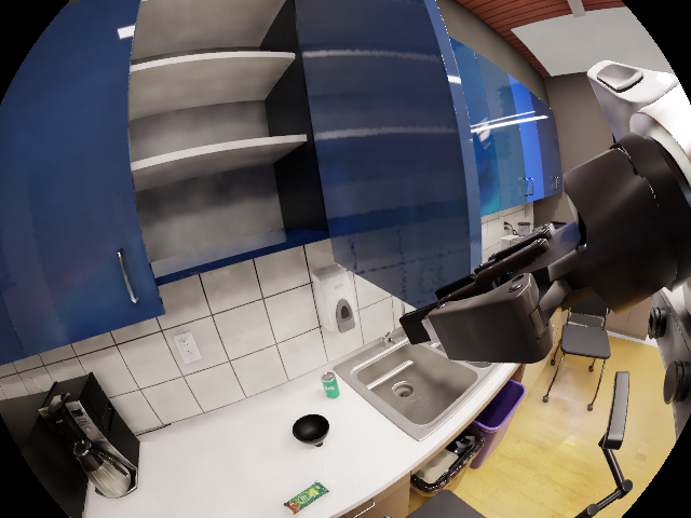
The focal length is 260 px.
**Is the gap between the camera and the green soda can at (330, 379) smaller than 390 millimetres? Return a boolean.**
False

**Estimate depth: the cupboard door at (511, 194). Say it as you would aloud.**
One thousand one hundred forty-eight millimetres

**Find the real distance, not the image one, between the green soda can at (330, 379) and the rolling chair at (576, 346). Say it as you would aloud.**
One thousand seven hundred three millimetres

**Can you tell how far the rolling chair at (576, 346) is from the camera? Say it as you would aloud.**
One thousand two hundred thirty-seven millimetres

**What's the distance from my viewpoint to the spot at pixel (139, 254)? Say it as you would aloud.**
Four hundred one millimetres

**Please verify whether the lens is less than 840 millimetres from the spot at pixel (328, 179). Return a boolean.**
True

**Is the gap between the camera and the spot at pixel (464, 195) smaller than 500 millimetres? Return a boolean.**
True

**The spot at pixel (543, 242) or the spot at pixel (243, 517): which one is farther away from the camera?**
The spot at pixel (243, 517)

